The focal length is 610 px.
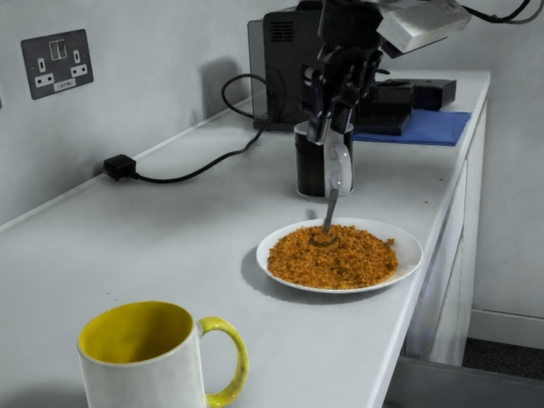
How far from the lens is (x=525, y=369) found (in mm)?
1925

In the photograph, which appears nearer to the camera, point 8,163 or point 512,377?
point 512,377

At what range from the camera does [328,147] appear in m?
0.878

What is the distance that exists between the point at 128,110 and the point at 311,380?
2.458ft

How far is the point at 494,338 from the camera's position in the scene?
2.065 metres

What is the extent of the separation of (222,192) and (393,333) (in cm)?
45.3

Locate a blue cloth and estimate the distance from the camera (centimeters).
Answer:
(455, 122), 125.4 centimeters

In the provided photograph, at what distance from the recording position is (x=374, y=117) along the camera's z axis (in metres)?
1.302

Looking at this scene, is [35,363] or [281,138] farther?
[281,138]

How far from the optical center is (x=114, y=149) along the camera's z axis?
1.096 m

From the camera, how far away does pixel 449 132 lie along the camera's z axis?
1.192 meters

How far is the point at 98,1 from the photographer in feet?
3.351

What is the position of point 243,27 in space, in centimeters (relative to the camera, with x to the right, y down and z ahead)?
(-7.2, -44.4, 154.8)

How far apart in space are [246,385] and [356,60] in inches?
15.01

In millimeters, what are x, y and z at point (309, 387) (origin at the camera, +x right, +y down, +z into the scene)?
(31, 152, 507)

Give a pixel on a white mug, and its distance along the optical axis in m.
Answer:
(163, 346), 0.477 m

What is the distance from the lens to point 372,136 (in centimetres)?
119.5

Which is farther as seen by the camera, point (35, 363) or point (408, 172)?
point (408, 172)

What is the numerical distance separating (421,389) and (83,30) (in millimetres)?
741
